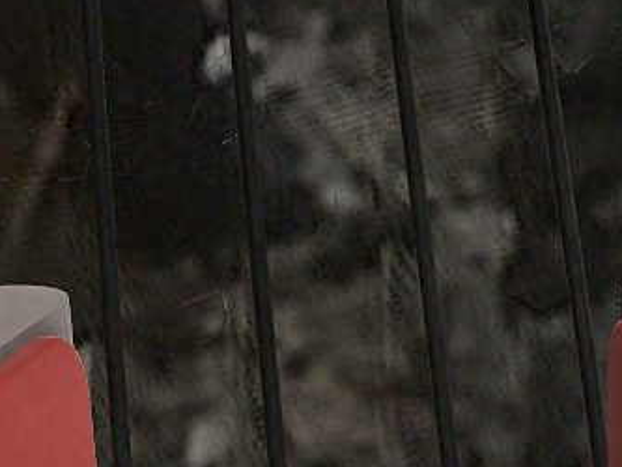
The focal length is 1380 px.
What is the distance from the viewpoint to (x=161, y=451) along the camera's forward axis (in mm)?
265

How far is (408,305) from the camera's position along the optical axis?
0.883ft

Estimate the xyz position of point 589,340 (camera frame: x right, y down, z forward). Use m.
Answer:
(0.045, 0.017, 0.220)

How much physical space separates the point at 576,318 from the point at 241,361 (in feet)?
0.250

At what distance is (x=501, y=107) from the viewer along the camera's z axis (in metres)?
0.273

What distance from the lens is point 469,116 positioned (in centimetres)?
27.3

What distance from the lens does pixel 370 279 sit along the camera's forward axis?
271mm

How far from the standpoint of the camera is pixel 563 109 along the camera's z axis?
0.890ft

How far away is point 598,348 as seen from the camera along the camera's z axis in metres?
0.263

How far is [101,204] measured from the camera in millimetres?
233

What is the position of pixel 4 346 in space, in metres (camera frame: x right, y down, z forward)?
(-0.030, 0.011, 0.139)

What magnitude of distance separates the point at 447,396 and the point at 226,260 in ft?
0.225

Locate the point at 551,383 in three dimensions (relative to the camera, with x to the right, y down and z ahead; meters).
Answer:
(0.047, 0.029, 0.263)

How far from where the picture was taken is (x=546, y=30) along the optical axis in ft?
0.767
